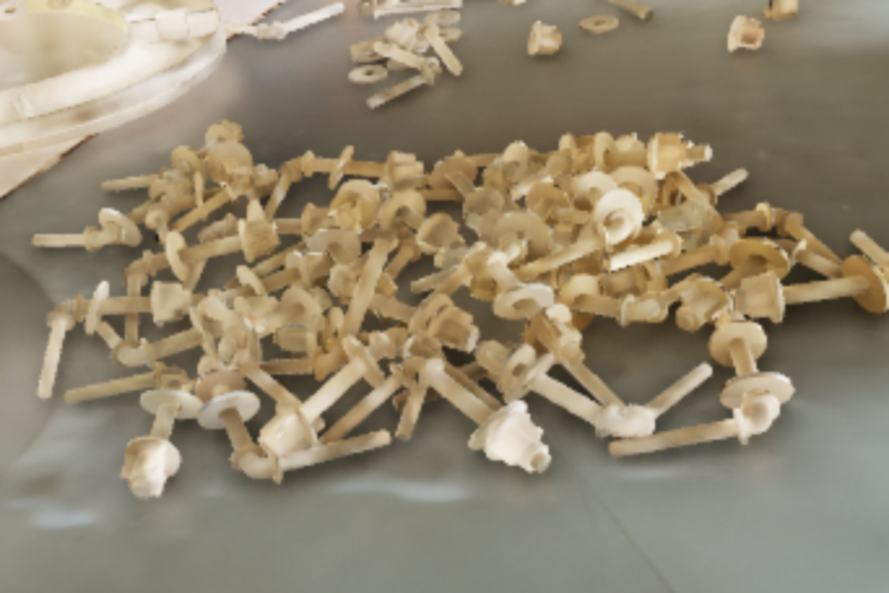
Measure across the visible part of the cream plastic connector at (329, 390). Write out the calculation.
Physical span ~ 8.6 cm
Opposite edges: (258, 442), (410, 331)
Span in the image = sqrt((410 - 258)**2 + (442 - 331)**2) = 188 px
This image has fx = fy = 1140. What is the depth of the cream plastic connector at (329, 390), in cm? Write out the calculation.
Depth = focal length * physical span / span in the image = 1140 * 8.6 / 188 = 52.1 cm
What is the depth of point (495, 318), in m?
0.56
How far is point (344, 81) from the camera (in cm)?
84.6
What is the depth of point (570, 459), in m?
0.47
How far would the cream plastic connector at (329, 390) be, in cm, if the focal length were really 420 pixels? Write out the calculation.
Depth = focal length * physical span / span in the image = 420 * 8.6 / 188 = 19.2 cm
